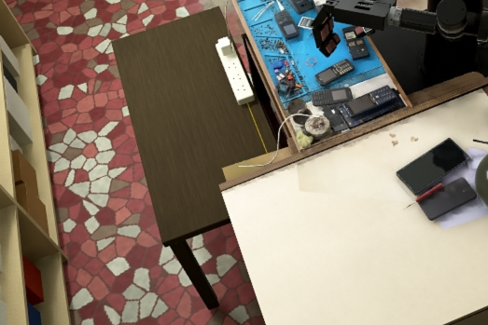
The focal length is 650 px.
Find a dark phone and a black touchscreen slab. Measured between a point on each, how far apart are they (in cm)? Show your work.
Dark phone: at (459, 195), depth ≈ 151.8 cm
Black touchscreen slab: at (421, 181), depth ≈ 154.9 cm
Offset in the image plane ≈ 8.8 cm
Depth offset = 154.9 - 151.8 = 3.1 cm
Total distance = √(offset in the image plane² + depth offset²) = √(8.8² + 3.1²) = 9.3 cm
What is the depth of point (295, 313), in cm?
141.8
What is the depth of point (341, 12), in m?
1.60
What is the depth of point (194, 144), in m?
1.95
